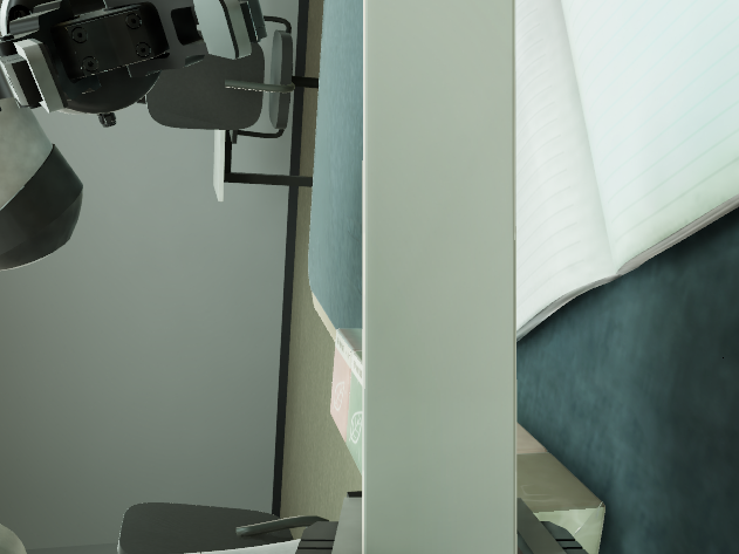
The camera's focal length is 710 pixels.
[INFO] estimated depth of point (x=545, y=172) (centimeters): 31.4
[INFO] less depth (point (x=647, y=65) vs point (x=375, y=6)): point (x=375, y=6)
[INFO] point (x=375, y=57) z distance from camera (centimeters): 10.6
